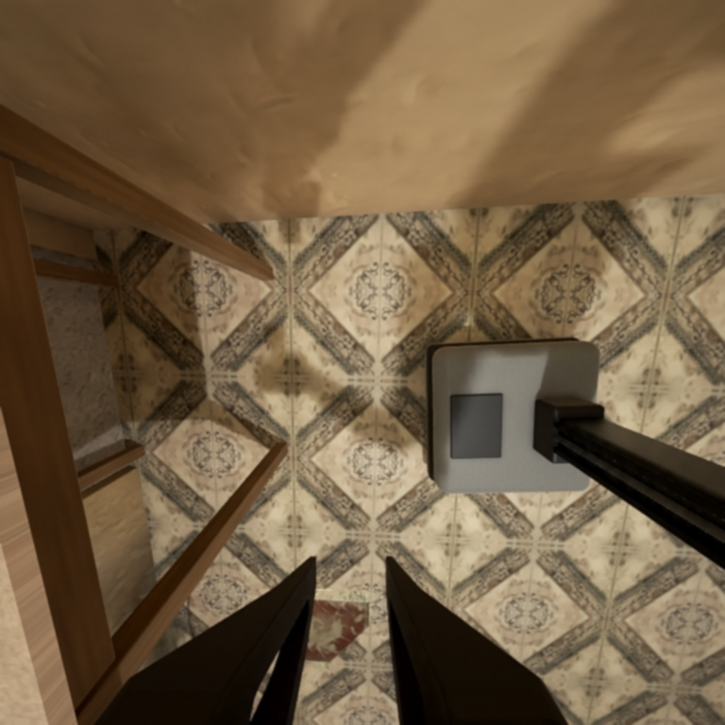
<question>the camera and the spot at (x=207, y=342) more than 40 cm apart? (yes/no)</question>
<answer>Yes.</answer>
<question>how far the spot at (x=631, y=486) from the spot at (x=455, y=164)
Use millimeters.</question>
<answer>Approx. 785 mm.</answer>
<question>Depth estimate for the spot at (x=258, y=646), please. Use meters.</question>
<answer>Approx. 0.054 m.</answer>
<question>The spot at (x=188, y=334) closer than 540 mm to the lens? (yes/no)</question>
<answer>No.</answer>
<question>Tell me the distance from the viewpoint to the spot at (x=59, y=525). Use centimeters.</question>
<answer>Approx. 28.1 cm.</answer>
